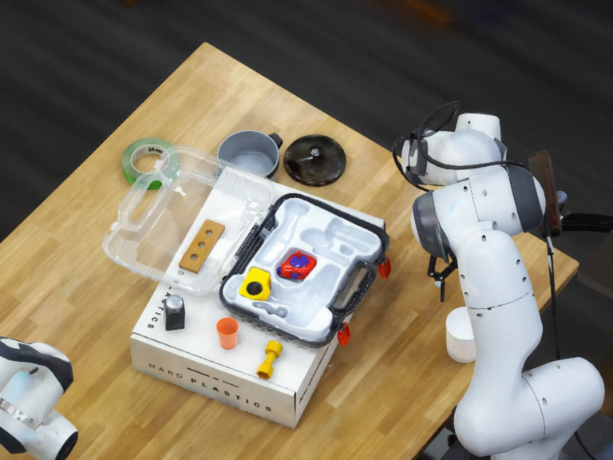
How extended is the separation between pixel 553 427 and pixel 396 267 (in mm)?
767

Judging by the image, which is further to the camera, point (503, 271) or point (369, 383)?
point (369, 383)

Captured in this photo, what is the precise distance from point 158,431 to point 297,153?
0.672m

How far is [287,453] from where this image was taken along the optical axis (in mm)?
4448

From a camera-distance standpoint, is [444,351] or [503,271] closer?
[503,271]

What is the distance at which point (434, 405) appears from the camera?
4.507 m

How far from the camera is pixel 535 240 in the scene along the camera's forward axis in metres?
4.725

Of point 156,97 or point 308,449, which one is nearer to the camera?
point 308,449

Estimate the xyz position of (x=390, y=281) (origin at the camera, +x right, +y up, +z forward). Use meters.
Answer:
(0.158, -0.097, 4.670)

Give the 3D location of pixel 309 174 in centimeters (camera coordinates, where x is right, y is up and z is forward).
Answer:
(0.5, 10.7, 480.6)

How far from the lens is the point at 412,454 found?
4.447m

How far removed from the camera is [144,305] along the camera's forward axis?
182.65 inches

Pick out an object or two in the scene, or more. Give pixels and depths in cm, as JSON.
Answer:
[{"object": "yellow toy", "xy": [259, 283], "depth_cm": 446.1}, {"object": "brown toy plank", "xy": [201, 237], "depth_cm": 457.3}, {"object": "tray", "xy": [326, 277], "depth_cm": 450.1}, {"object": "black toy pot lid", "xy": [302, 160], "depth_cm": 482.3}, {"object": "toolcase", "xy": [245, 196], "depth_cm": 464.1}, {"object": "green tape roll", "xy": [152, 144], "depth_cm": 483.5}]

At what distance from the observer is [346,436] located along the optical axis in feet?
14.661

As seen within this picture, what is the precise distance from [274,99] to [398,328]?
597 millimetres

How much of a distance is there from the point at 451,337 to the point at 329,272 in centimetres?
25.1

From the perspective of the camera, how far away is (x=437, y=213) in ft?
13.096

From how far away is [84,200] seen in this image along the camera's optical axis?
188.41 inches
